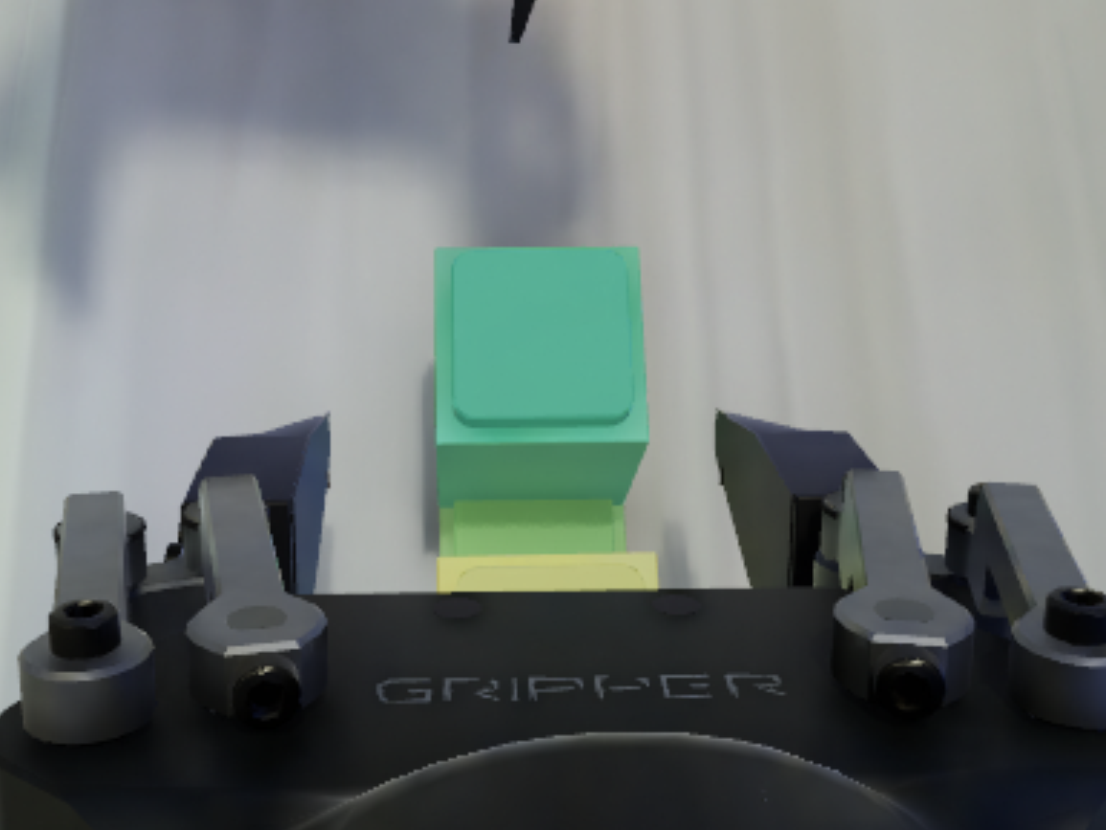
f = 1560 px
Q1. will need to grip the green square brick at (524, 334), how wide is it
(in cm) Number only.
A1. 3.2

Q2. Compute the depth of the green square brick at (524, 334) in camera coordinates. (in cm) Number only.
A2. 22.9

